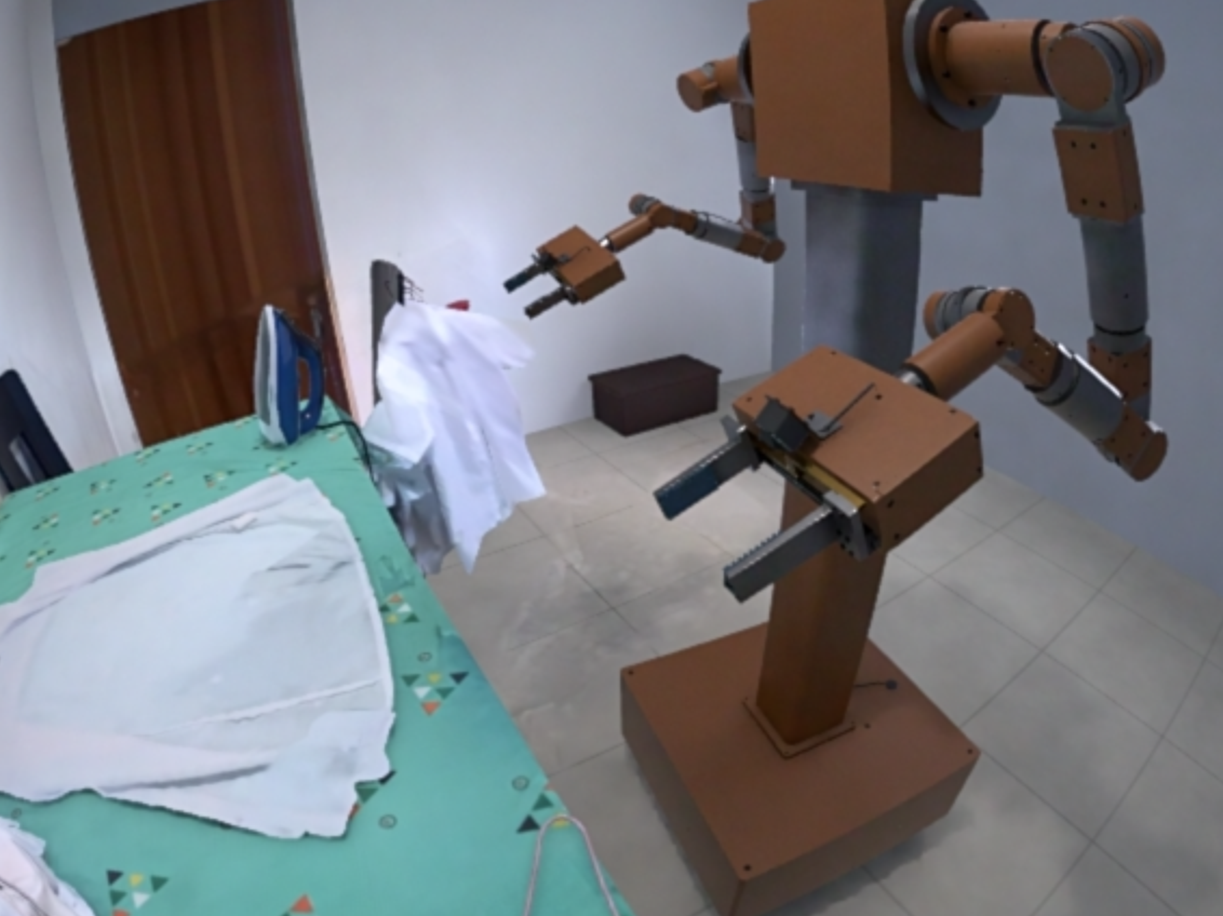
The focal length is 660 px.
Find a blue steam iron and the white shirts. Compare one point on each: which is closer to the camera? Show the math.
Blue steam iron: pixel (284, 405), depth ~ 109.6 cm
White shirts: pixel (437, 428), depth ~ 141.6 cm
Compare the depths: 109.6 < 141.6
Closer: blue steam iron
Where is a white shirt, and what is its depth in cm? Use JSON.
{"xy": [195, 698], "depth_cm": 59.3}
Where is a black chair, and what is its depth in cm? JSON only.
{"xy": [1, 407], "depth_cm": 123.8}
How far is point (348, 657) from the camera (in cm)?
64.2
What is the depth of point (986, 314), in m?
0.394
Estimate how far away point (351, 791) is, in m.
0.492
